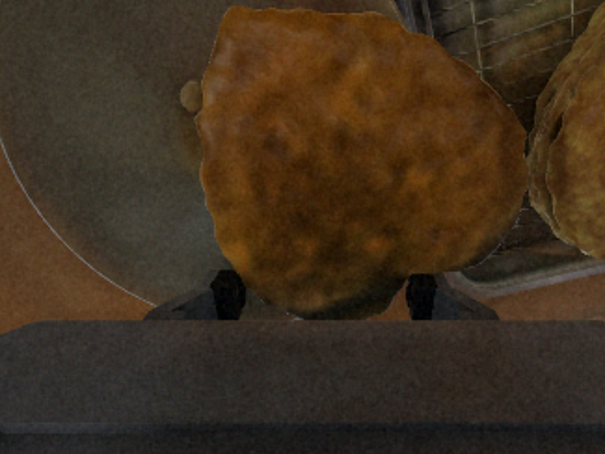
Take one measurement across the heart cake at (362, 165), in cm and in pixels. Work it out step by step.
Physical size ≈ 12.2 cm
Edge pixels: (202, 159), (528, 173)
Size in the image = √((528 − 202)² + (173 − 159)²) = 326 px
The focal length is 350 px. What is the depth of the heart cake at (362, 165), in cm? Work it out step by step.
Distance = focal length × physical size ÷ size in the image = 350 × 12.2 ÷ 326 = 13.1 cm
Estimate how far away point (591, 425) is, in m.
0.080
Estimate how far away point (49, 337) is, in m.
0.104
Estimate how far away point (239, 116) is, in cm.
12.4
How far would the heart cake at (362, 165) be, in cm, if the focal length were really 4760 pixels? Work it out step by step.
Distance = focal length × physical size ÷ size in the image = 4760 × 12.2 ÷ 326 = 178.1 cm
